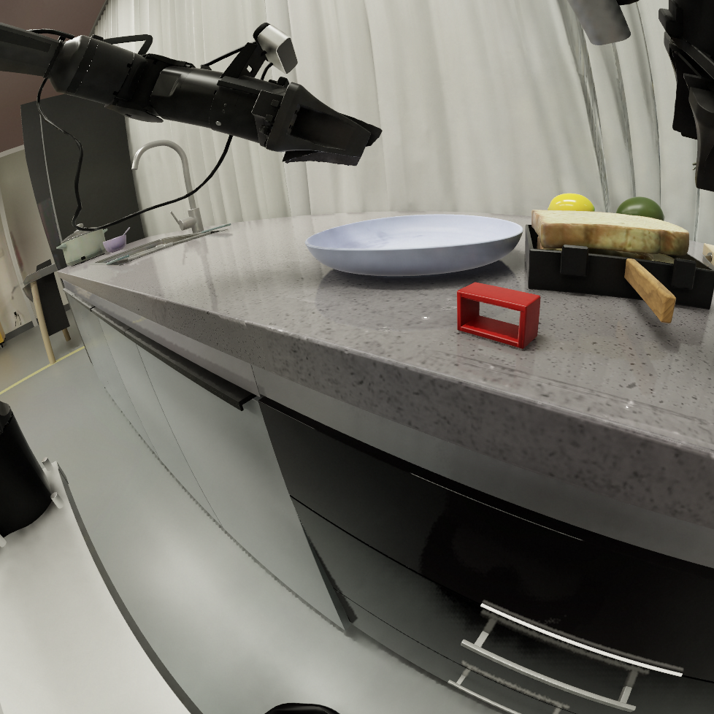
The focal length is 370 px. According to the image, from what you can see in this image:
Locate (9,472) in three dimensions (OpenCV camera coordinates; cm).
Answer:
(-27.6, 9.1, 18.9)

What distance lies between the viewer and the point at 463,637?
317 mm

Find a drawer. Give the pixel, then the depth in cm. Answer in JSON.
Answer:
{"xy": [436, 668], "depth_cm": 46.2}

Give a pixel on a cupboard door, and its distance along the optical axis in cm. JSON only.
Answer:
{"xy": [195, 417], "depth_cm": 54.1}

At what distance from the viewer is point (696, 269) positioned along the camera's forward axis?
0.607ft

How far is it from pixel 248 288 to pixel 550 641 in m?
0.43

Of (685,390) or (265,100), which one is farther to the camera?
(265,100)

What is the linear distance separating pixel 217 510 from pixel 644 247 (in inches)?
37.14

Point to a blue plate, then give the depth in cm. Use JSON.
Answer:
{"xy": [404, 250], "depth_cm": 26.1}

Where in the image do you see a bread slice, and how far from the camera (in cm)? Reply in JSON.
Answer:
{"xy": [592, 228], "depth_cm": 21.9}

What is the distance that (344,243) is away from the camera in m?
0.42

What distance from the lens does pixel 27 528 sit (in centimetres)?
19.7

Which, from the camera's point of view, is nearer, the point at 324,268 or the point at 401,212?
the point at 324,268

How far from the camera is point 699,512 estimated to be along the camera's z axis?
9.7cm

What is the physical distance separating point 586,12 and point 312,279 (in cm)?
30.1

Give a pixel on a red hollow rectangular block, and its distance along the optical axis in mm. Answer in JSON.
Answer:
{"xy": [470, 293], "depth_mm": 186}

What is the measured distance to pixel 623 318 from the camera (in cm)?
19.4

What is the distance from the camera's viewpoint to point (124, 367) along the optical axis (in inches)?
34.69

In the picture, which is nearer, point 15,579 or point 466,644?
point 15,579

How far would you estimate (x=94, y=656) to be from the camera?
11.9 cm

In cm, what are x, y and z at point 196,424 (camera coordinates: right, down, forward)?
(-26.1, 10.9, 55.5)

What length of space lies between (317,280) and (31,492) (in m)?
0.32
